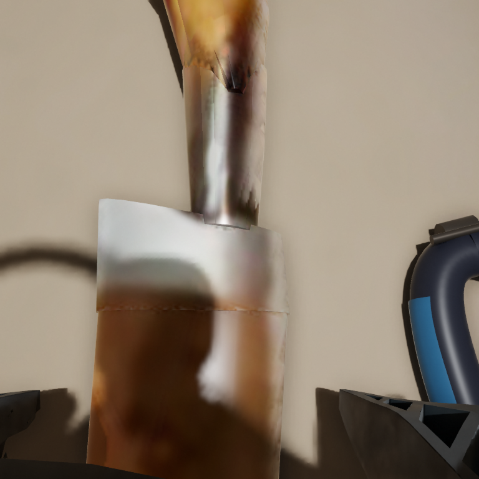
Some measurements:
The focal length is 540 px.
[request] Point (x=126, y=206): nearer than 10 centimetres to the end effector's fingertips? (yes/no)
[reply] yes
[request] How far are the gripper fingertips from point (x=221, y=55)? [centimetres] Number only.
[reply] 8.5
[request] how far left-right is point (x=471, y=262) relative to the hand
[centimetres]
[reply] 7.3 right
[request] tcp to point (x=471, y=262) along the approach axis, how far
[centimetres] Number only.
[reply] 2.6
